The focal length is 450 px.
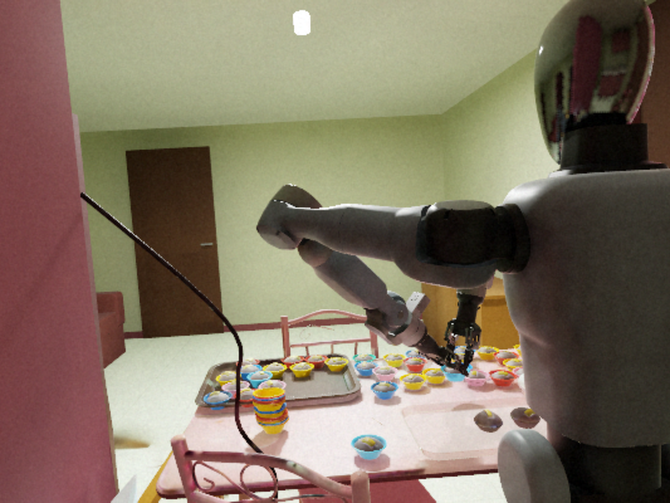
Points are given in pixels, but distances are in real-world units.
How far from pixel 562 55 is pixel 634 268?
0.308 meters

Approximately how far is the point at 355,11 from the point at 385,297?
5.877 ft

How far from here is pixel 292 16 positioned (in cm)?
223.5

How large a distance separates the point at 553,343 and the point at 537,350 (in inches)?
2.49

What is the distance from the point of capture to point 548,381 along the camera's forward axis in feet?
2.199

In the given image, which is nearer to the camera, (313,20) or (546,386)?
(546,386)

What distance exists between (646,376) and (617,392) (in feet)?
0.139

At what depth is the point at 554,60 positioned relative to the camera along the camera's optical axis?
25.64 inches

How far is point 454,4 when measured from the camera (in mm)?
2230

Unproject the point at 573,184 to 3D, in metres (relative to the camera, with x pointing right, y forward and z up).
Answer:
(0.304, 0.580, 0.085)

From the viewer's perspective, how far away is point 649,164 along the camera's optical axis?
1.996 feet

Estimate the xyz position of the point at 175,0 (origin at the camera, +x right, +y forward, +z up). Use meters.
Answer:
(-0.718, 1.979, 1.127)

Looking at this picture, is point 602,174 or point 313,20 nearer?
point 602,174

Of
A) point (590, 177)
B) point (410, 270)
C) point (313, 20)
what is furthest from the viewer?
point (313, 20)

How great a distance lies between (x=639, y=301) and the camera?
22.75 inches

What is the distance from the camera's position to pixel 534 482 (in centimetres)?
64.4

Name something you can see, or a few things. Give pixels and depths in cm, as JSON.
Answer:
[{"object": "gray cake", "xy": [493, 424], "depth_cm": 100.8}]

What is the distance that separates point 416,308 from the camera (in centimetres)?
109.2
